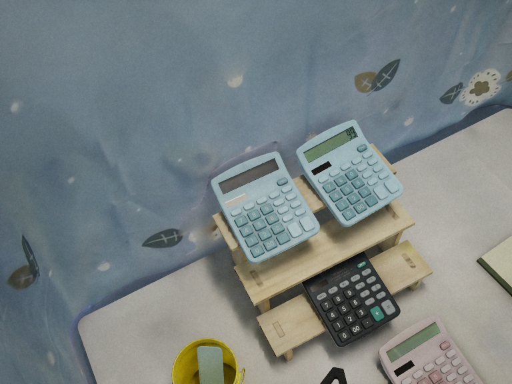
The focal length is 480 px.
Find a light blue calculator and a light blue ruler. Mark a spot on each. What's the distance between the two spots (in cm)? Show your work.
Light blue calculator: at (262, 215), depth ≈ 72.7 cm
Light blue ruler: at (208, 360), depth ≈ 71.5 cm
Difference across the image ≈ 23.1 cm
Depth difference = 72.7 - 71.5 = 1.2 cm
Straight-line distance = sqrt(difference across the image^2 + depth difference^2) = sqrt(23.1^2 + 1.2^2) = 23.1 cm
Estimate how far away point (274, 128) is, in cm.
75.0
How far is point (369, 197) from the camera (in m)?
0.745
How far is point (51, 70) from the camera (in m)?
0.488
